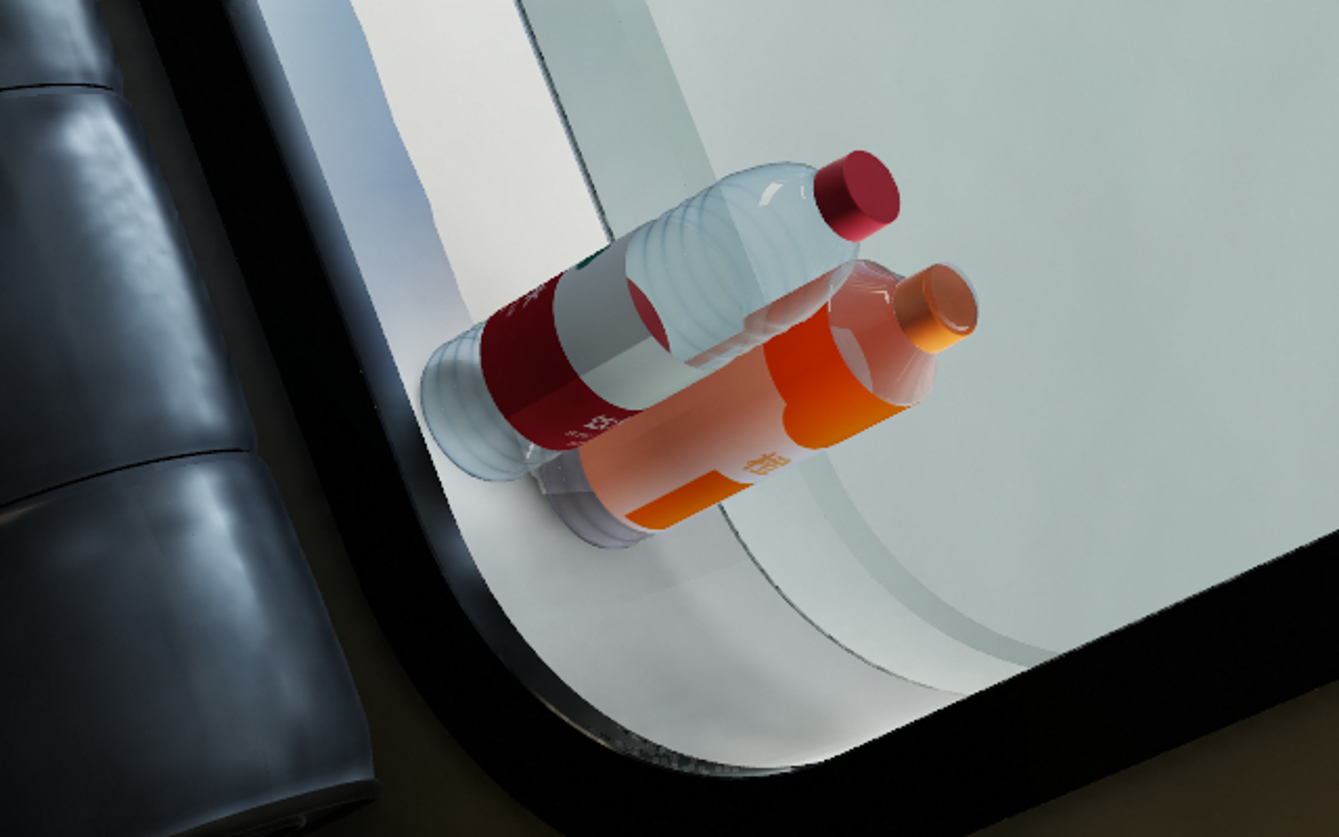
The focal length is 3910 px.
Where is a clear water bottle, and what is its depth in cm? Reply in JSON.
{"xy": [708, 298], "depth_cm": 145.6}
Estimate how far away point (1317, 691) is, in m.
1.290
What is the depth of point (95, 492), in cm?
149.9
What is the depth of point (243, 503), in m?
1.542
